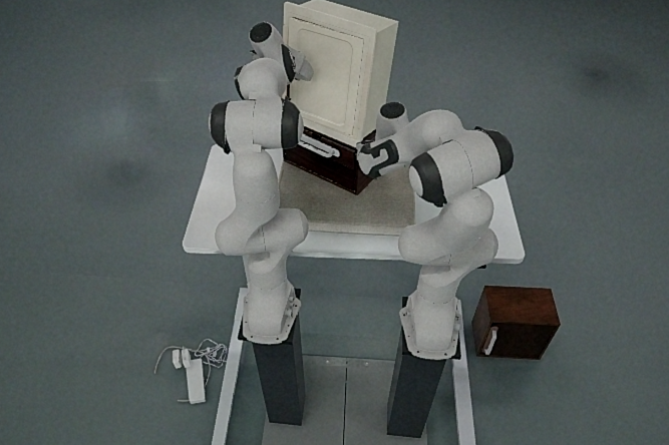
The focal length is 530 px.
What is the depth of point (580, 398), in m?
2.345
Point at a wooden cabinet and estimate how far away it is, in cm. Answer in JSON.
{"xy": [515, 319], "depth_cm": 227.6}
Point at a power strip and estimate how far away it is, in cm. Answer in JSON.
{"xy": [194, 388], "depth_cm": 241.3}
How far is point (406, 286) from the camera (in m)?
2.787
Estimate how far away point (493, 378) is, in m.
2.423
